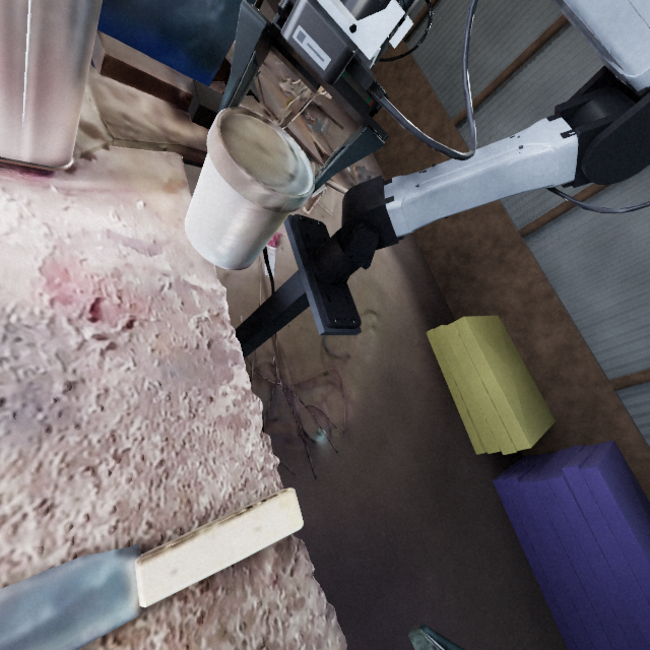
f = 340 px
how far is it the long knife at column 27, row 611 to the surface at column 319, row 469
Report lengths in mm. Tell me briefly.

1440 mm

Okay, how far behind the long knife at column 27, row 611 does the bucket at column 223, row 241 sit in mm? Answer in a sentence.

The bucket at column 223, row 241 is farther by 125 mm.

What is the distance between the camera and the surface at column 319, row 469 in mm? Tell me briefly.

Maybe 1536 mm.

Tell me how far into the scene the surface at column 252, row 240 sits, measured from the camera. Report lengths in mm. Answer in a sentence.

It's 320 mm away.

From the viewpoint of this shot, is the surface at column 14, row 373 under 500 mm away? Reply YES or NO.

YES

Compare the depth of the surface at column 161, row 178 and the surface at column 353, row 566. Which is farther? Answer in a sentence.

The surface at column 353, row 566, it's more distant.

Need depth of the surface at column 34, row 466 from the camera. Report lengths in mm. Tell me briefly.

227 mm or so.

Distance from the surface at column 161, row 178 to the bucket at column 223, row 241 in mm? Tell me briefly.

About 174 mm apart.

